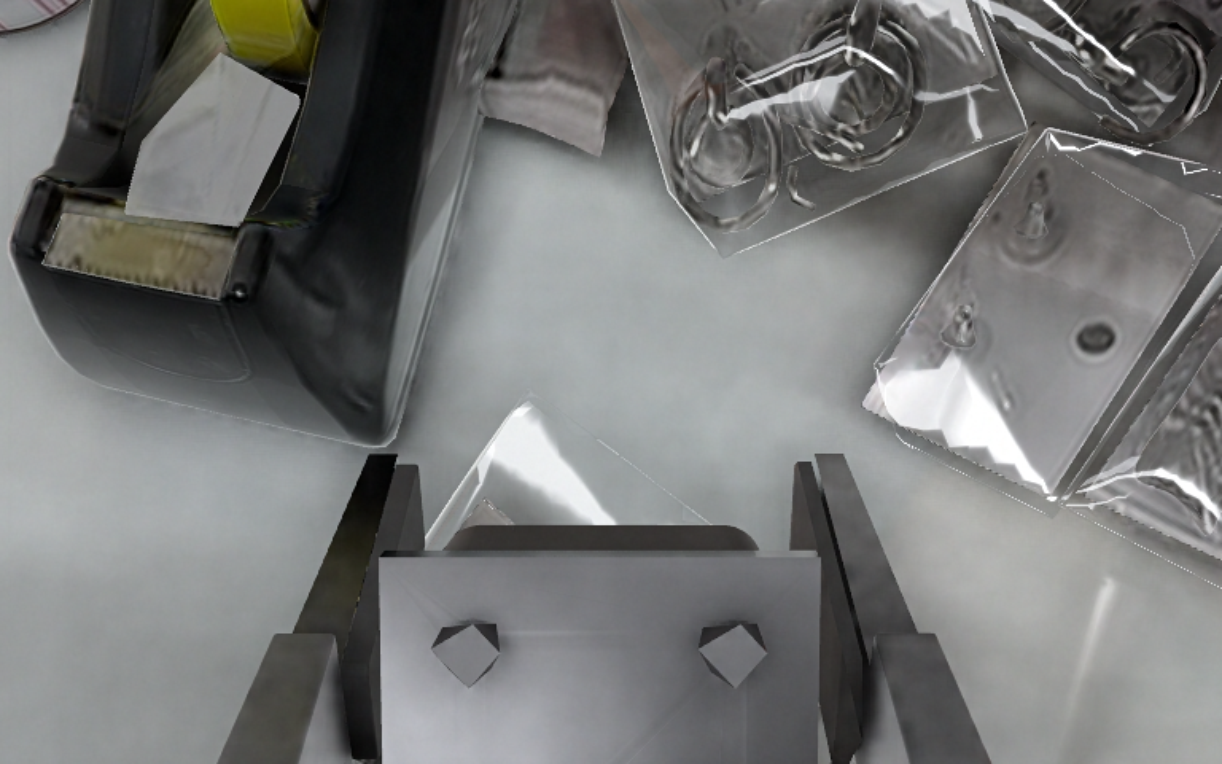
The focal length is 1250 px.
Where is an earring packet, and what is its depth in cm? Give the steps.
Pixel: (1041, 381)
Edges: (952, 469), (1159, 153)
Apparent size = √((1159 − 952)² + (469 − 153)²) = 378 px
Physical size ≈ 6.2 cm
Distance from the camera = focal length × physical size ÷ apparent size = 1250 × 6.2 ÷ 378 = 20.5 cm
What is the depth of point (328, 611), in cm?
14.6
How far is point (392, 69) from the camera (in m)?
0.185
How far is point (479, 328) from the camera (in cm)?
21.9
